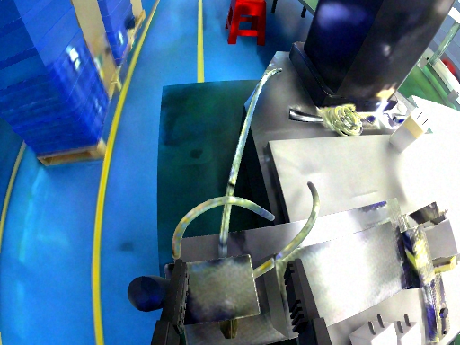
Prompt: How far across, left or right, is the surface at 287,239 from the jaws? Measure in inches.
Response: right 2.0 in

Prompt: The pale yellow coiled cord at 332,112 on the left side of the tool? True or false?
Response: false

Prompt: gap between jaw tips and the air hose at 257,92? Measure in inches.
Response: roughly 8.3 in

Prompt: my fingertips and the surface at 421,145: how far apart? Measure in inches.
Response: roughly 15.8 in

